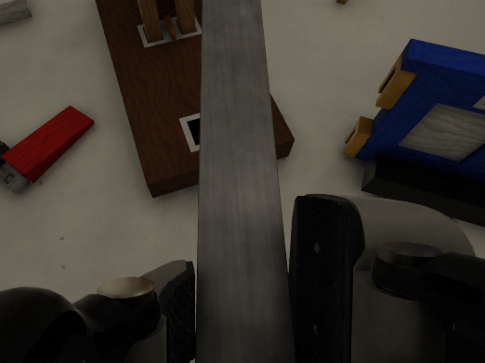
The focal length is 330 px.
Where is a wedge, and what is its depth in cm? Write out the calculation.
Position in the image: (32, 156)
Endpoints: (16, 170), (78, 110)
Apparent size = √((78 - 16)² + (170 - 110)²) = 86 px
Real size ≈ 6.9 cm
Depth = focal length · real size / apparent size = 330 · 6.9 / 86 = 26.5 cm
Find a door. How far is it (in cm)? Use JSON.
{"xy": [462, 104], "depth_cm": 17.7}
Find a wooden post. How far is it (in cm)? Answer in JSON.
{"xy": [151, 13], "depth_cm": 25.5}
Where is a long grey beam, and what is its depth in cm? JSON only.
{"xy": [233, 114], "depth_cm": 10.8}
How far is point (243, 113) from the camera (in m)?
0.108
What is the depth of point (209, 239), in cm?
8.9
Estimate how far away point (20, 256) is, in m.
0.227
